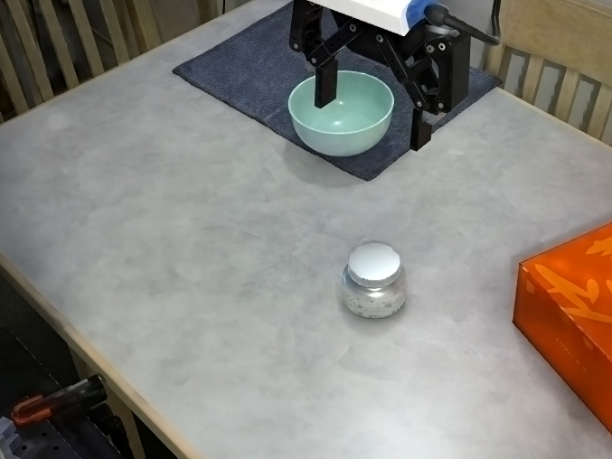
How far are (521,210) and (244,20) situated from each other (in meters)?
0.651

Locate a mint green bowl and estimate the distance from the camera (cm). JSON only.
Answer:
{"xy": [367, 95], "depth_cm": 144.5}

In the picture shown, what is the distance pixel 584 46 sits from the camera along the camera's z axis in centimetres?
143.6

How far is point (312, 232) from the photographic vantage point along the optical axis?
130.3 cm

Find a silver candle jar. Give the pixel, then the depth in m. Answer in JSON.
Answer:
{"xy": [393, 299], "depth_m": 1.168}

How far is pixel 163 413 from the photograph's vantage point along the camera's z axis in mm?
1104

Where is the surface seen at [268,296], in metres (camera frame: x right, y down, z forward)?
(-0.047, 0.084, 1.224)

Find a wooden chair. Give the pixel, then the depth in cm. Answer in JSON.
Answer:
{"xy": [531, 20], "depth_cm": 147.7}

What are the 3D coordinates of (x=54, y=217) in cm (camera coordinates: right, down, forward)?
(-34.5, -1.7, 135.5)

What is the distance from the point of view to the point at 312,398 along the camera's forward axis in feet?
3.628

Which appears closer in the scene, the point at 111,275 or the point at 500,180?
the point at 111,275

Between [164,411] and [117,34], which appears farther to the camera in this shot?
[117,34]

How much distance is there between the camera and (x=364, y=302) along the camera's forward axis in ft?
3.825

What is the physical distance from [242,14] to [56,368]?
0.906 m

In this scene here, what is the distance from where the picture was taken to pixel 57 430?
3.693 feet

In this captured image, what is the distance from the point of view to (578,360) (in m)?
1.054

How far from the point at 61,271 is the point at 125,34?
99.5 cm

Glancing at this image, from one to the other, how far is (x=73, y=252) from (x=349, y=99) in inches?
18.16

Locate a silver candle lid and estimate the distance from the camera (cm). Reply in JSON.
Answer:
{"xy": [371, 273], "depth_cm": 115.5}

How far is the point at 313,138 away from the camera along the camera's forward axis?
1.357m

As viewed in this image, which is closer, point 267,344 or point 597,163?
point 267,344
